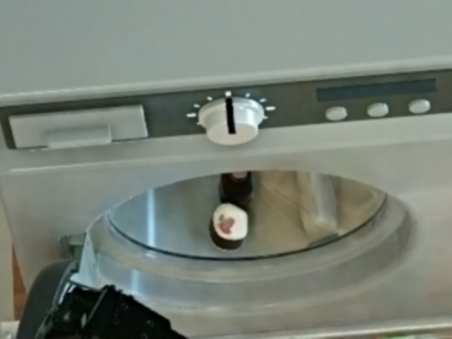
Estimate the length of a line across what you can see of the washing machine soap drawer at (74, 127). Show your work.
True size ≈ 10.2 cm
Endpoints: (12, 133), (144, 122)
Size in the image = √((144 - 12)² + (133 - 122)²) = 132 px
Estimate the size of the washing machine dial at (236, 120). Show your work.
True size ≈ 4.8 cm
Endpoints: (199, 120), (261, 120)
Size in the image = 261 - 199 = 62 px
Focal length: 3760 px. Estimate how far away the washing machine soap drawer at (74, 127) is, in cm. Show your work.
Distance = focal length · true size / size in the image = 3760 · 10.2 / 132 = 290.5 cm
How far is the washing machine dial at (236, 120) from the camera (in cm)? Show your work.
Distance = focal length · true size / size in the image = 3760 · 4.8 / 62 = 291.1 cm
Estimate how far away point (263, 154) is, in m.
2.913
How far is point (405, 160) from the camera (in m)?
2.938
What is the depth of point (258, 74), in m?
2.830
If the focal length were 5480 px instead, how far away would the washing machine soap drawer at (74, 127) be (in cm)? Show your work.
Distance = focal length · true size / size in the image = 5480 · 10.2 / 132 = 423.5 cm
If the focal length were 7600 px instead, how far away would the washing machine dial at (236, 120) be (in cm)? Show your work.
Distance = focal length · true size / size in the image = 7600 · 4.8 / 62 = 588.4 cm
